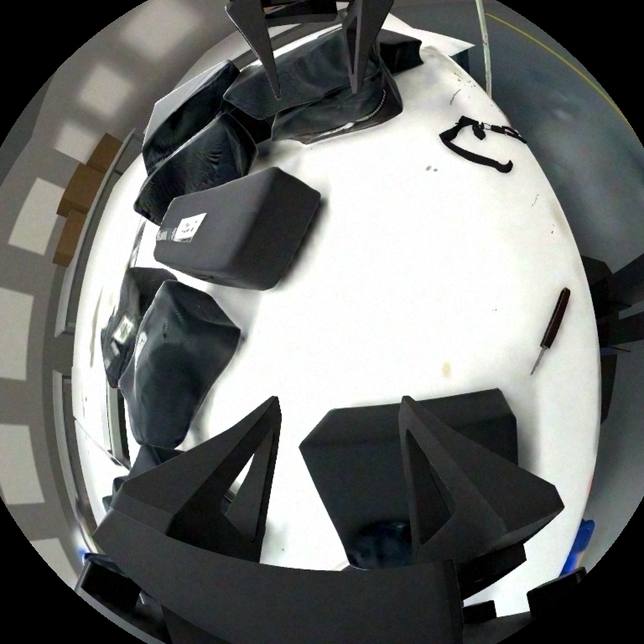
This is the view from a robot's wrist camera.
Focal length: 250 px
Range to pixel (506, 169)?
22.7 cm
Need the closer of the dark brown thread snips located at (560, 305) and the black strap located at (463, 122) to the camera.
the dark brown thread snips
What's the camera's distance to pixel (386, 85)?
26.9 cm
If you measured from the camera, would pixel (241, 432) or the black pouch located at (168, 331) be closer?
pixel (241, 432)
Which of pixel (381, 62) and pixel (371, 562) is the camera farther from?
pixel (381, 62)
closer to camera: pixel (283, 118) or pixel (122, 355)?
pixel (283, 118)
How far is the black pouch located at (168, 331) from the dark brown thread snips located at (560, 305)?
44.8 cm
